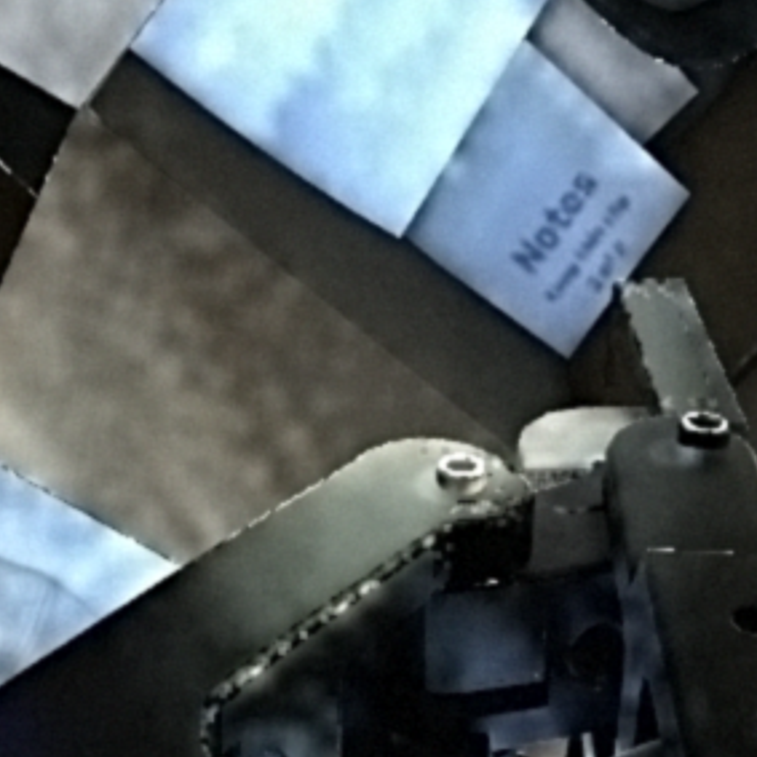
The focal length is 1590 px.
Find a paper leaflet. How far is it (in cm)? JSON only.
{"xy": [576, 175], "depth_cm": 57.9}
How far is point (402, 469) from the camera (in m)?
0.122
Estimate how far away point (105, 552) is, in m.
0.649
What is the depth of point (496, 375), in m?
0.543
